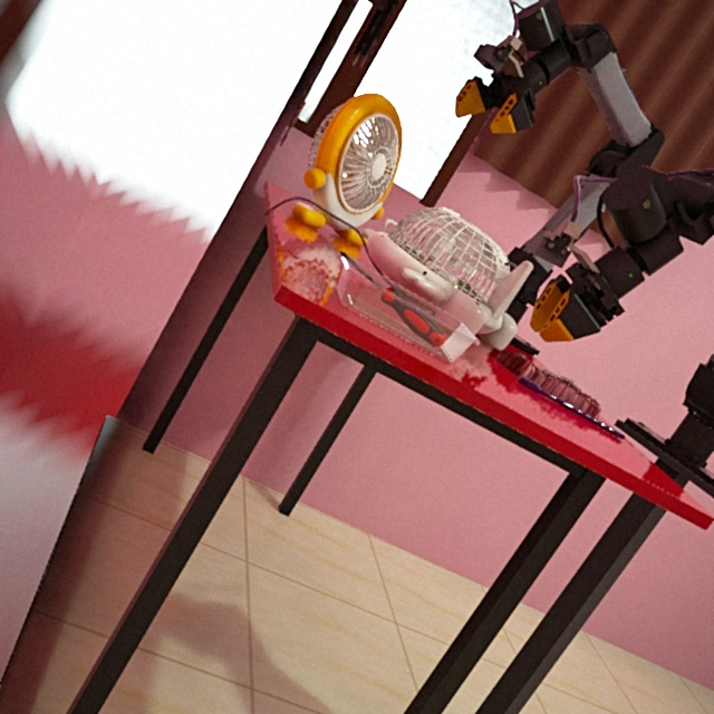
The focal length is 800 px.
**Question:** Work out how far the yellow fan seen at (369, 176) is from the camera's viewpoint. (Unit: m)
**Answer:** 1.48 m

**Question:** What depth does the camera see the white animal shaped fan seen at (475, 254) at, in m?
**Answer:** 1.23 m

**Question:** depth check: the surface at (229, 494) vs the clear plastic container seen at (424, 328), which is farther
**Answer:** the surface at (229, 494)

